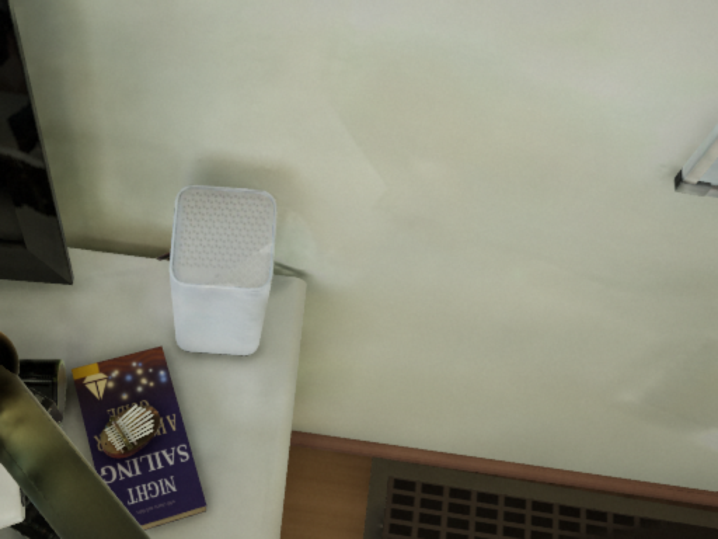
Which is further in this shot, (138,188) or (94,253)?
(94,253)

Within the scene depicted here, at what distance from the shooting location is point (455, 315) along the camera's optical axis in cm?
133.7

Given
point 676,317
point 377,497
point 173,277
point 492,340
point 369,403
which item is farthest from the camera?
point 377,497

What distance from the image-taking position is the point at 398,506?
1785 mm

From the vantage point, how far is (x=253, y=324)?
43.82 inches

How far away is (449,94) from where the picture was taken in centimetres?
94.1

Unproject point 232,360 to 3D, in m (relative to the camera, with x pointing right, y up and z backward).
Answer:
(-0.148, -0.106, -1.193)

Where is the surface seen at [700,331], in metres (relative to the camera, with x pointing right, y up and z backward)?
(0.438, -0.080, -1.311)

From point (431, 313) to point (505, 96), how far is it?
1.514ft

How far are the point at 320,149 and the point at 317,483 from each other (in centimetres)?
89.6

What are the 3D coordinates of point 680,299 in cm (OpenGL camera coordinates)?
(39.1, -3.7, -124.1)

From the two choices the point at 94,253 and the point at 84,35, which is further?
the point at 94,253

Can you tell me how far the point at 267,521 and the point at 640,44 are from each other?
0.626 metres

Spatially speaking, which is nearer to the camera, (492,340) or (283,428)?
(283,428)

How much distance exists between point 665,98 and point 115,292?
0.660m

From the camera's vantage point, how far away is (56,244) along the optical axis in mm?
1074

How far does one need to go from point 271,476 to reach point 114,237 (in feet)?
1.154

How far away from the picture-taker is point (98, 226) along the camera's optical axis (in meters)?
1.223

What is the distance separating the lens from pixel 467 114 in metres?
0.964

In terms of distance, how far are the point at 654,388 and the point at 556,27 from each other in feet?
2.559

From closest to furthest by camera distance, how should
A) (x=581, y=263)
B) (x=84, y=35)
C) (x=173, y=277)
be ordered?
(x=84, y=35) → (x=173, y=277) → (x=581, y=263)

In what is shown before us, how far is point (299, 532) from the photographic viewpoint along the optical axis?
173.9cm

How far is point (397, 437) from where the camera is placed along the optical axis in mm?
1775
